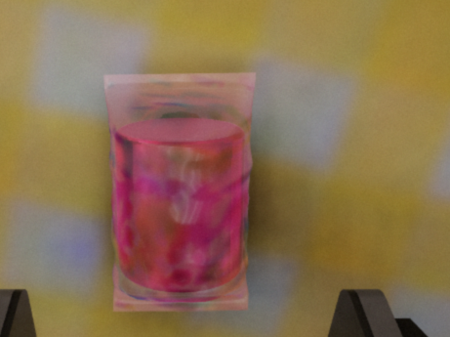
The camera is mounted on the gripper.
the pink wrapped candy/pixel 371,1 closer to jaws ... The pink wrapped candy.
